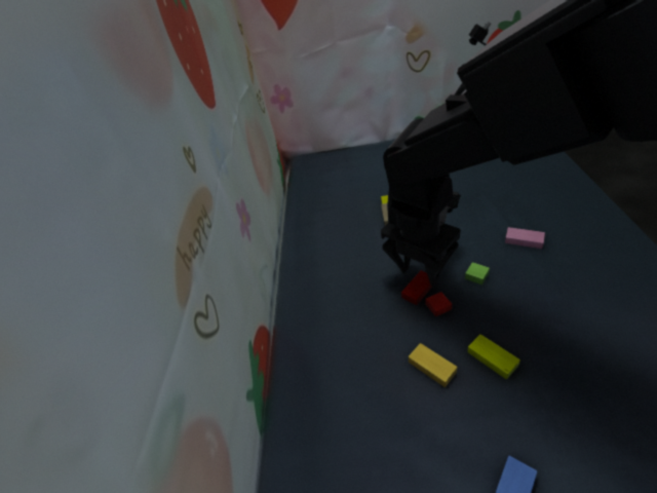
Depth check: is the pink block at x=526, y=239 in front of pixel x=426, y=356 from the camera's point of view? (Y/N)
N

Of the small green block at x=475, y=276 and pixel x=470, y=75, which has the smaller depth? Reply in plain English.
Looks like pixel x=470, y=75.

Of the bright yellow block at x=477, y=349 and pixel x=546, y=140, which is a longer way from the camera? Reply in plain English.
My answer is the bright yellow block at x=477, y=349.

